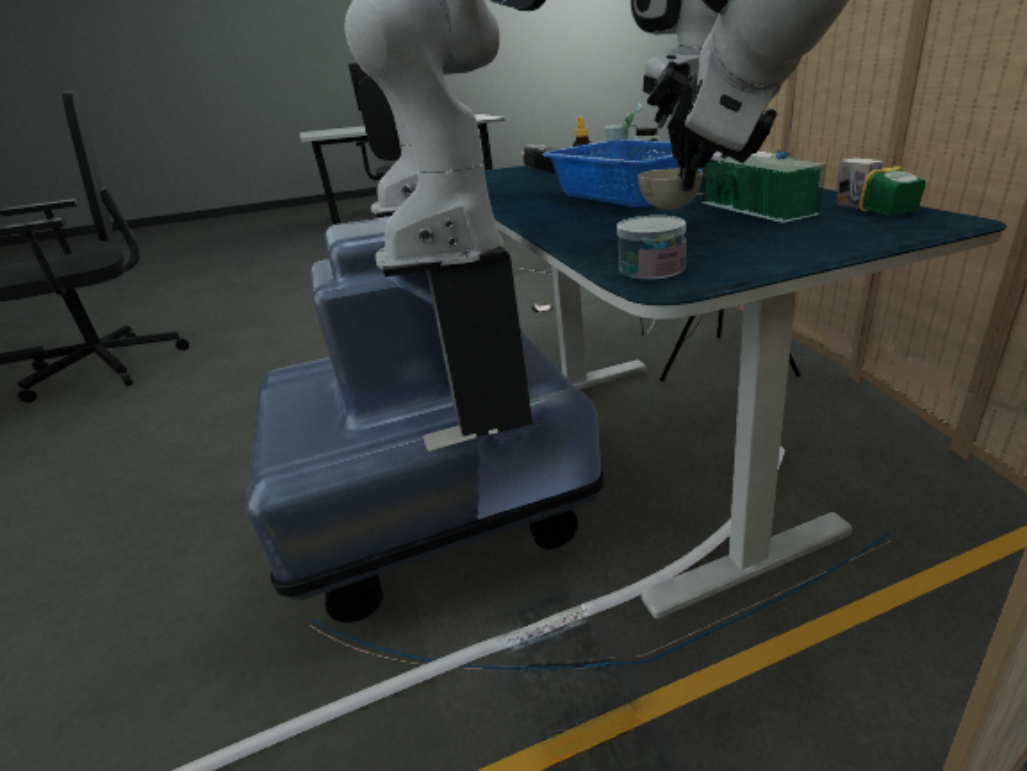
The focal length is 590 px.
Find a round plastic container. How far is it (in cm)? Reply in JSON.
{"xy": [658, 254], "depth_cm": 83.5}
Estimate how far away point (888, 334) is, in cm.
194.3
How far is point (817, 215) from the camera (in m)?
1.13
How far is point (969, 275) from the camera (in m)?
1.60
